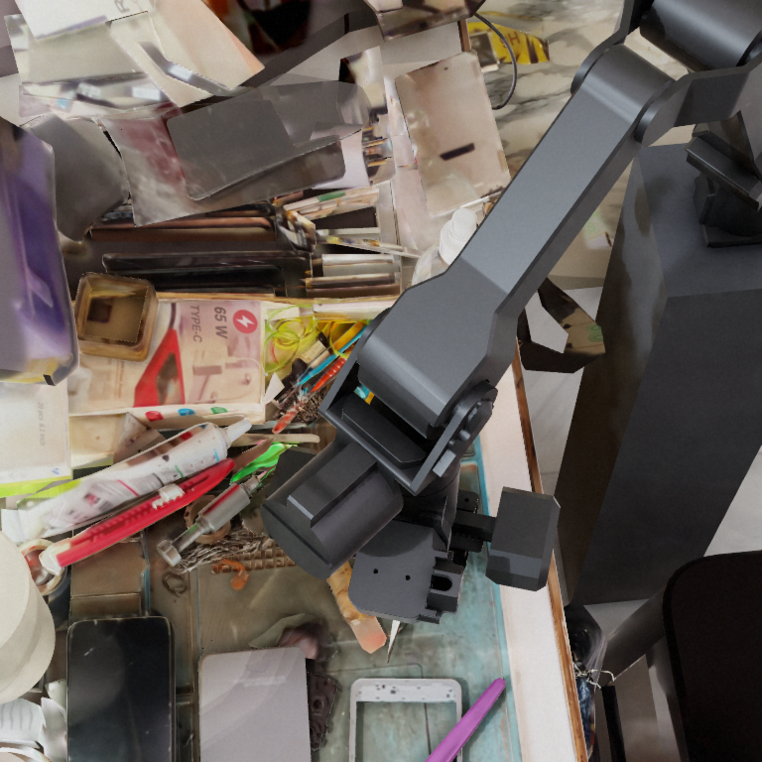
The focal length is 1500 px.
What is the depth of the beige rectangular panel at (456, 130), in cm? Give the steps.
Physical span ≈ 6.7 cm
Edge pixels: (410, 143), (494, 120)
Apparent span = √((494 - 410)² + (143 - 120)²) = 87 px
Distance = focal length · physical span / apparent span = 1500 · 6.7 / 87 = 115.5 cm
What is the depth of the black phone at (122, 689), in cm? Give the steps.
Physical span ≈ 7.3 cm
Edge pixels: (66, 689), (175, 689)
Apparent span = 175 - 66 = 109 px
Distance = focal length · physical span / apparent span = 1500 · 7.3 / 109 = 100.5 cm
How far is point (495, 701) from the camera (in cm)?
101.1
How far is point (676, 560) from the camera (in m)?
1.712
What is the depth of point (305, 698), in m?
1.006
